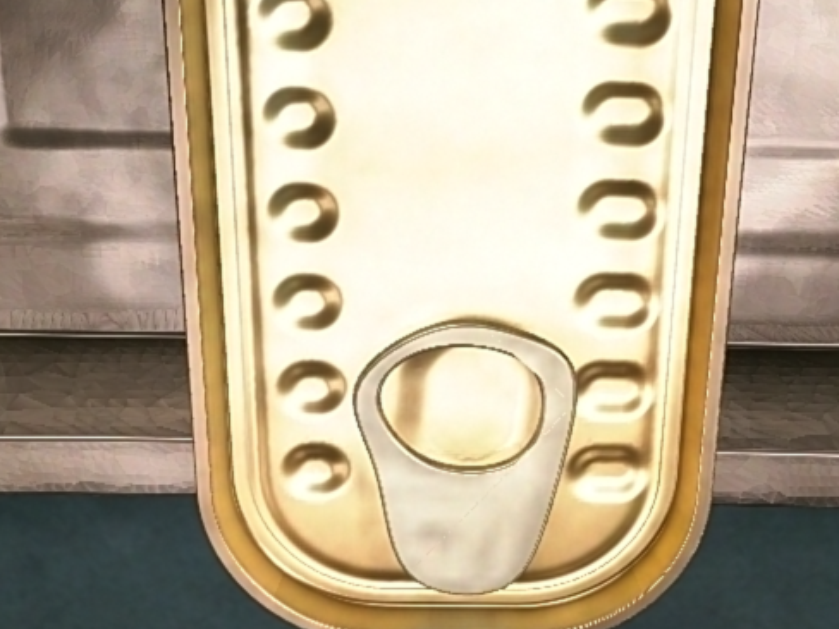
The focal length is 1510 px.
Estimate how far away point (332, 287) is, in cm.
15.3
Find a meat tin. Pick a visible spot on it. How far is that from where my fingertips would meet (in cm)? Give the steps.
Where the fingertips would meet: pixel (366, 371), depth ≈ 11.9 cm
Meat tin: pixel (508, 116), depth ≈ 14.6 cm
Ahead = object depth - fingertip depth = 14.6 - 11.9 = 2.7 cm
Right of the fingertips ≈ 1.2 cm
Down from the fingertips ≈ -2.3 cm
Total distance = √(ahead² + right² + down²) = √(2.7² + 1.2² + (-2.3)²) = 3.7 cm
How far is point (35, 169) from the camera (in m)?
0.240
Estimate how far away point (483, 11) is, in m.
0.141
